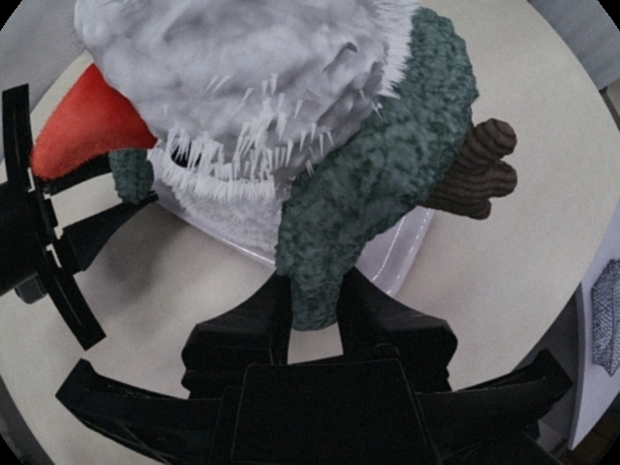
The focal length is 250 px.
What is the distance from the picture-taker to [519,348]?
18.7cm

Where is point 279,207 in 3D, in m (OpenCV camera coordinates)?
(-0.013, -0.010, 0.105)

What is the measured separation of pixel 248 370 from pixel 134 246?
23.2 centimetres

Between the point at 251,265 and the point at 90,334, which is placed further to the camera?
the point at 251,265

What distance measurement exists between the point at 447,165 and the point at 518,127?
0.848 feet

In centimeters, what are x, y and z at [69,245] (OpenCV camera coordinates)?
(-13.5, 0.7, 9.8)

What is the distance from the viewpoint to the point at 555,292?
18.9 centimetres

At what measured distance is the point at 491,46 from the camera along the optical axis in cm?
20.9

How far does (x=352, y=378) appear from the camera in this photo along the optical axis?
29mm

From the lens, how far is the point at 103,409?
0.121 feet

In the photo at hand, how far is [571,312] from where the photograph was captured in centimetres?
26.4

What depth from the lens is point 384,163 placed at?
6.4 centimetres

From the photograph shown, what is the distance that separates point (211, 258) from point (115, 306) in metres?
0.13

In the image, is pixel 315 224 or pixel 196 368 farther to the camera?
pixel 315 224

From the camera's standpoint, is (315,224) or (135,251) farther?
(135,251)

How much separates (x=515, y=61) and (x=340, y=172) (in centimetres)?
37.1

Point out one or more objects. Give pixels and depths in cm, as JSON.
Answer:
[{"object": "plush snowman", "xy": [158, 90], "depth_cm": 3.4}]

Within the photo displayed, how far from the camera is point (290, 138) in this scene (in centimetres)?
4.6
